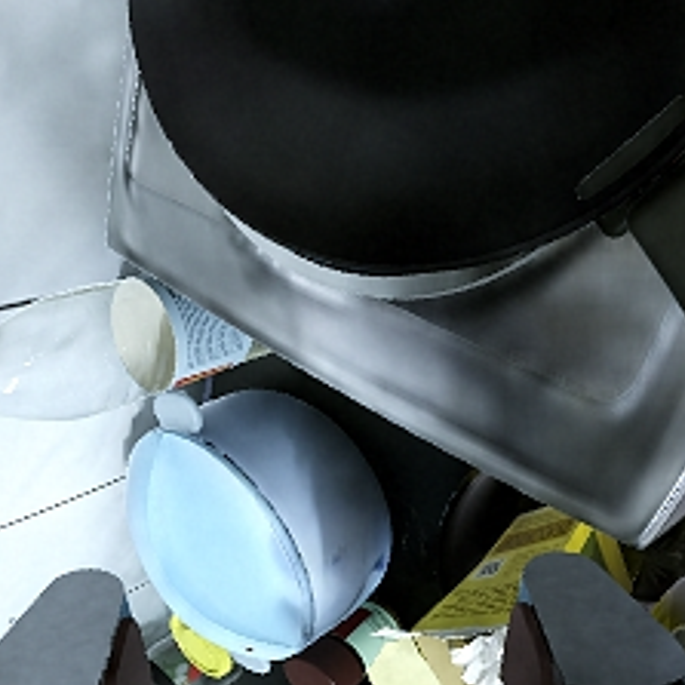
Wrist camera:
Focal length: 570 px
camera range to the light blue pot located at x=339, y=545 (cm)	36.5
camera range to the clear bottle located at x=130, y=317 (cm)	30.0
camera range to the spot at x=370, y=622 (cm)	42.5
